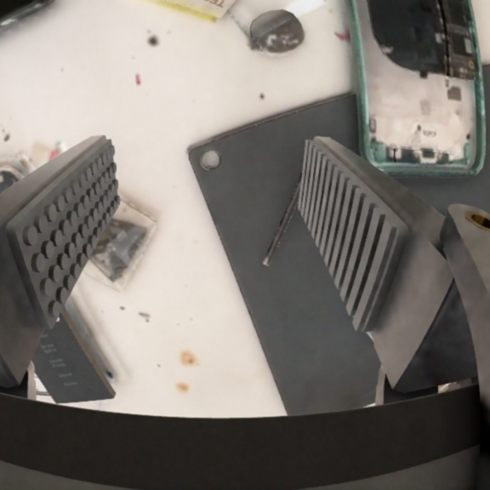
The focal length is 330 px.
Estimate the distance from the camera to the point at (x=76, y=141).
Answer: From where the picture was taken, the point at (x=76, y=141) is about 14.7 cm away.
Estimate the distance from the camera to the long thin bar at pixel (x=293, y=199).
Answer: From where the picture was taken, the long thin bar at pixel (x=293, y=199) is about 14.5 cm away.
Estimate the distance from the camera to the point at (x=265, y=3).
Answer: From where the picture was taken, the point at (x=265, y=3) is about 12.1 cm away.
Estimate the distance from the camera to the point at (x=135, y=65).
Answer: From where the picture was taken, the point at (x=135, y=65) is about 13.4 cm away.
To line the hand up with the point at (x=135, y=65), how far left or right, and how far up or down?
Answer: Lining up the fingers on the point at (x=135, y=65) means moving them 3.5 cm left and 3.2 cm up.
